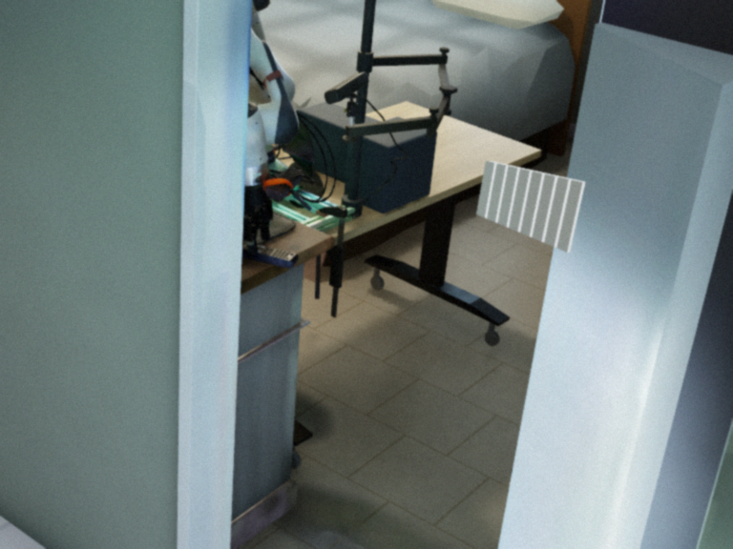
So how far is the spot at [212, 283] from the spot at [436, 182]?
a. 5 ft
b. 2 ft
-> a.
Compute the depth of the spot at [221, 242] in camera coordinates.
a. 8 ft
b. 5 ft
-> a.
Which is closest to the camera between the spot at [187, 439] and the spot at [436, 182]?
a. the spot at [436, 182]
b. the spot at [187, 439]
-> b.
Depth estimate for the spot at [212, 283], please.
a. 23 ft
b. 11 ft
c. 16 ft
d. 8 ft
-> d.
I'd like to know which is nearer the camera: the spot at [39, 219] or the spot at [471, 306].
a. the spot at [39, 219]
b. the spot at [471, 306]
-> a.
